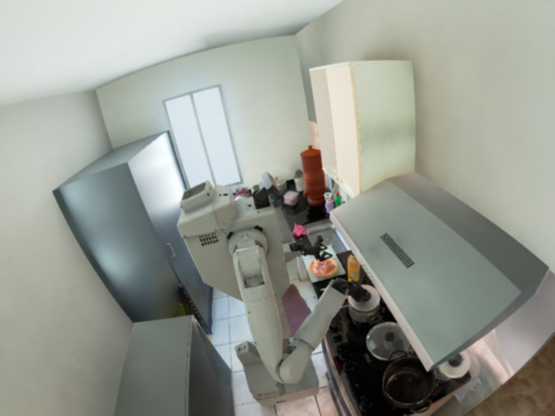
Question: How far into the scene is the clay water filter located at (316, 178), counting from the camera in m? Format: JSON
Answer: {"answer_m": 2.41}

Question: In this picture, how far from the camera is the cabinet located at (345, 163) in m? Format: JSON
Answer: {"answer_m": 1.22}

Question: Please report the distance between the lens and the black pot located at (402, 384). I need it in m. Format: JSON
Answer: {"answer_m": 0.85}

